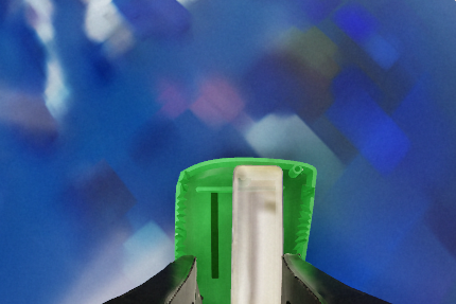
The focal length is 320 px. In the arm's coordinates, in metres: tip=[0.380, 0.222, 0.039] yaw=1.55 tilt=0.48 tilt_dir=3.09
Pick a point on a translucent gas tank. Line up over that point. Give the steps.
Translucent gas tank: at (261, 214)
Going straight down, the gripper lands at: (238, 270)
Offset right in the image ≈ 0.007 m
Offset up in the image ≈ 0.017 m
Image right, in the arm's axes = (cos(yaw), sin(yaw)) = (cos(1.55), sin(1.55)) = (0.021, 1.000)
Image up, in the arm's axes = (-sin(yaw), cos(yaw)) = (-1.000, 0.021)
Move = offset right * image right + offset up * image up = 0.007 * (0.021, 1.000) + 0.017 * (-1.000, 0.021) = (-0.017, 0.007) m
Target = tip + move = (0.380, 0.222) + (-0.017, 0.007) = (0.363, 0.229) m
Length of the move = sqrt((-0.017)^2 + 0.007^2) = 0.018 m
Lined up before moving (within 0.02 m)? 0.018 < 0.02, so yes
